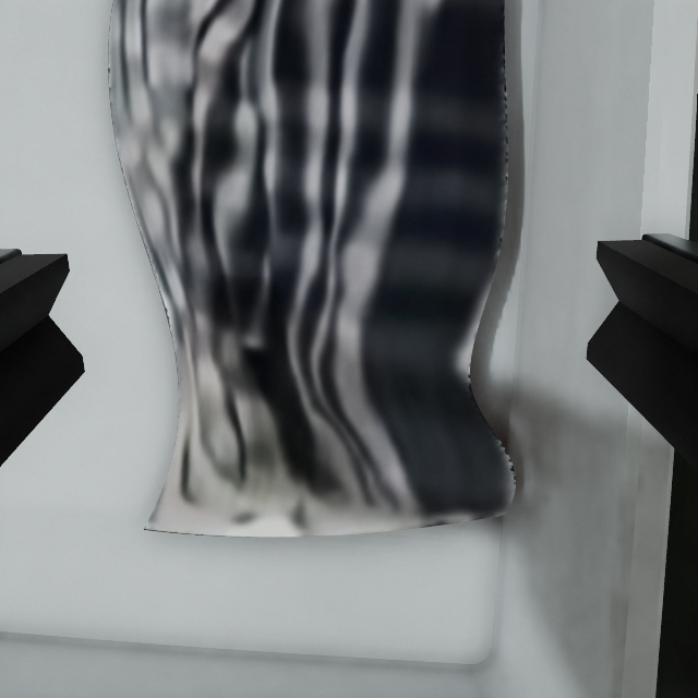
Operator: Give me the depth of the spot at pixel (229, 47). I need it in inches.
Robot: 6.7
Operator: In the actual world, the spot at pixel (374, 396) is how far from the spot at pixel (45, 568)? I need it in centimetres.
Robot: 9.7
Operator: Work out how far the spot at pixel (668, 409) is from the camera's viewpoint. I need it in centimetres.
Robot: 9.2
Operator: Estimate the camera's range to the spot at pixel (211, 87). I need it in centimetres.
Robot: 16.9
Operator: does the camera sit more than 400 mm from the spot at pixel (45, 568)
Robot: No
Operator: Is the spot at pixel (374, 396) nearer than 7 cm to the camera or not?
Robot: No
